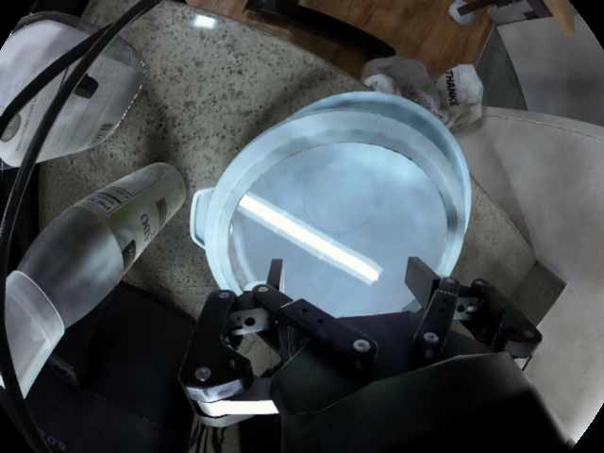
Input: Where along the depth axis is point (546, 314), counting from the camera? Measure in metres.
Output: 0.286 m
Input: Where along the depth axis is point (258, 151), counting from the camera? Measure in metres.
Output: 0.119 m
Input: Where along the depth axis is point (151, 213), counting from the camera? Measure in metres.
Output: 0.138 m
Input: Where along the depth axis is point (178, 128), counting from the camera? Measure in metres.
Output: 0.186 m
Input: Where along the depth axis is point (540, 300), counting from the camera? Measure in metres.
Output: 0.308 m
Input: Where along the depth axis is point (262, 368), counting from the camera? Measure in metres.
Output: 0.240 m
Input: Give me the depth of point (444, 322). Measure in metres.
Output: 0.075 m
